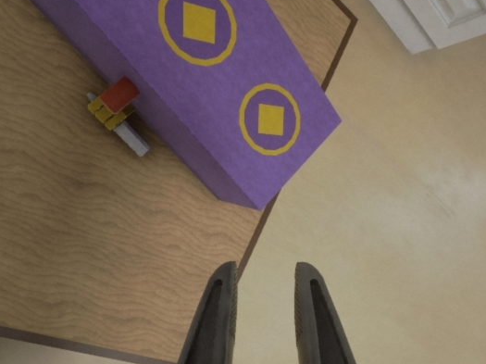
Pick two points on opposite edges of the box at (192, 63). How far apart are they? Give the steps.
Real size ≈ 16.1 cm
Edge pixels: (101, 122), (273, 13)
Size in the image = √((273 − 101)² + (122 − 13)²) = 204 px
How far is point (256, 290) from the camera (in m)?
0.725
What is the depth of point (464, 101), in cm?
99.2
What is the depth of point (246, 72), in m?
0.244
